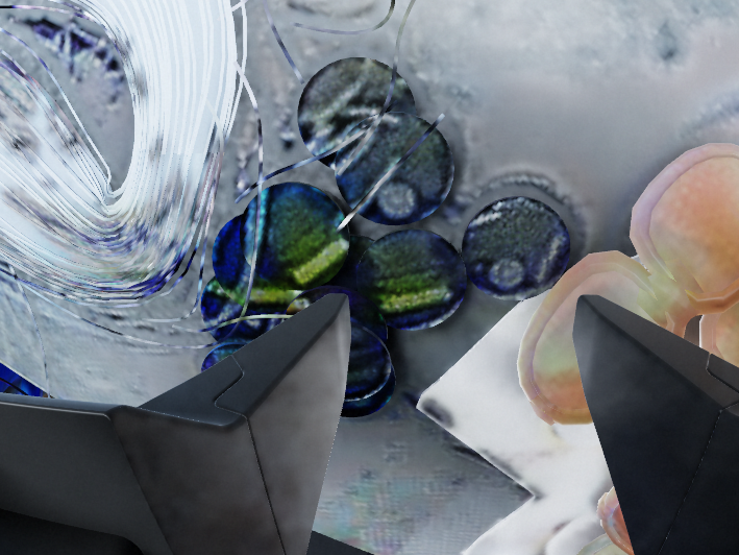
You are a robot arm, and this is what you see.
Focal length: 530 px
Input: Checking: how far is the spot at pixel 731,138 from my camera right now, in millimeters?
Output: The range from the camera to the spot at pixel 731,138 is 133 millimeters.
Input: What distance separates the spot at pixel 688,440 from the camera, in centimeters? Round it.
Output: Along the camera's viewing axis, the spot at pixel 688,440 is 6 centimeters out.
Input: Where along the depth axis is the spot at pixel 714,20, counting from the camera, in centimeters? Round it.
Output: The distance from the camera to the spot at pixel 714,20 is 12 centimeters.
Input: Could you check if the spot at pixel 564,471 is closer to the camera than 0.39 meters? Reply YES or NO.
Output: YES
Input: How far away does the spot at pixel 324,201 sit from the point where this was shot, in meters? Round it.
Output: From where the picture was taken, the spot at pixel 324,201 is about 0.15 meters away.
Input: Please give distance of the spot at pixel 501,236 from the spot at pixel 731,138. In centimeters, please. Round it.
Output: The 3D distance between the spot at pixel 501,236 and the spot at pixel 731,138 comes to 8 centimeters.
